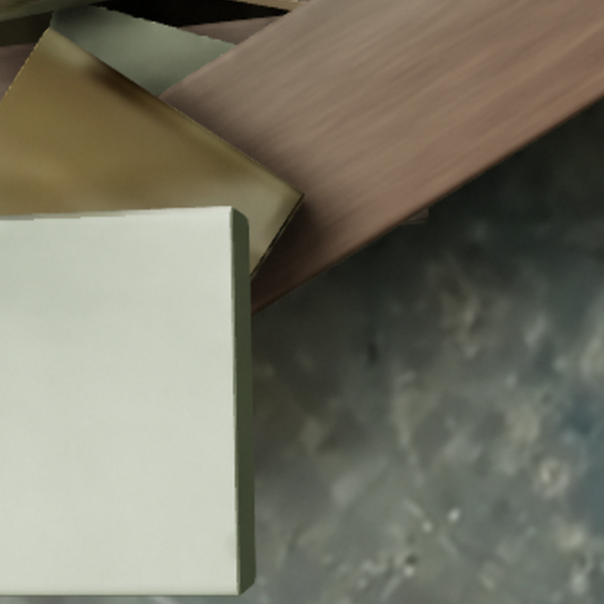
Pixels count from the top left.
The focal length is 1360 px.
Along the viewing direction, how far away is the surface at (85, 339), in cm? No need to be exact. Roughly 17 cm from the viewpoint.
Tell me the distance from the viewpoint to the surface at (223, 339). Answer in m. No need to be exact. That's 0.16 m.
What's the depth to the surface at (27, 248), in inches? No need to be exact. Roughly 7 in from the viewpoint.
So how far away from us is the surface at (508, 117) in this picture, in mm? Close to 271 mm.
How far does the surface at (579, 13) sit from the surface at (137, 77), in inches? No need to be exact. About 4 in, straight-line.
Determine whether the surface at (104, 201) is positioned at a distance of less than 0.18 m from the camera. Nope
